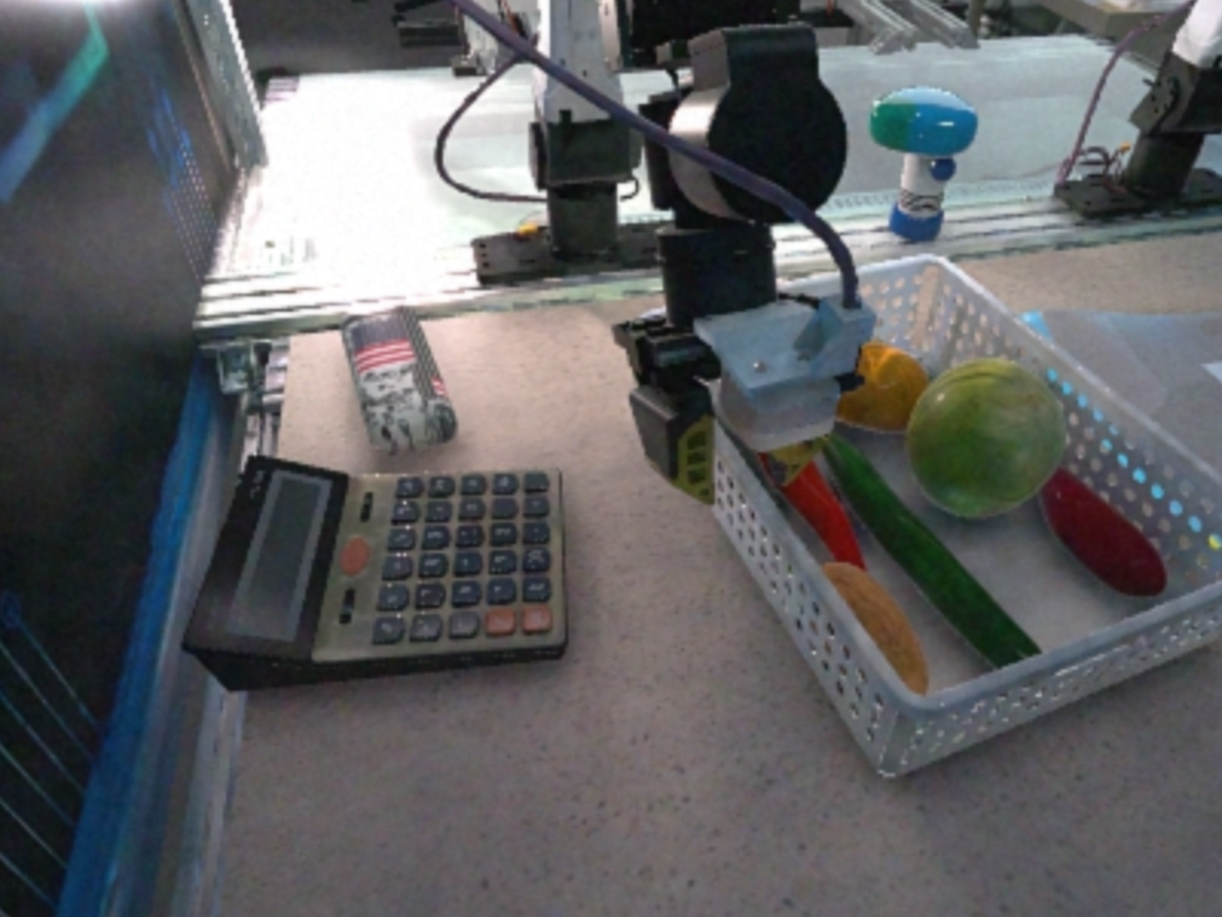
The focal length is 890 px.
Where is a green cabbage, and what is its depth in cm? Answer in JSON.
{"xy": [963, 438], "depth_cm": 53.0}
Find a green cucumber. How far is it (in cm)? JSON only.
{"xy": [881, 527], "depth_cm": 54.0}
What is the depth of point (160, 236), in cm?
67.5
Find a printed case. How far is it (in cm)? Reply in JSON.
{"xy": [404, 405], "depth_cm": 60.2}
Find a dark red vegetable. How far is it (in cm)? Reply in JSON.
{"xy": [1101, 557], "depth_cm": 52.3}
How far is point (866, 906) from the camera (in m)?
0.397
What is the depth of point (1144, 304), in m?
0.797
